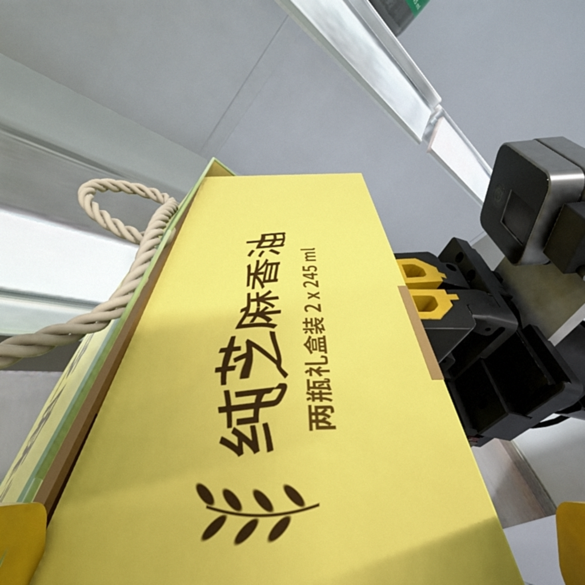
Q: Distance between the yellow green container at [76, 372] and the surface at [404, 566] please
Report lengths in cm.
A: 12.3 centimeters
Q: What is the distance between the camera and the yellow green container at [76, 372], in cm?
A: 13.2 centimeters
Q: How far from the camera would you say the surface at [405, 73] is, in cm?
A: 26.8 centimeters
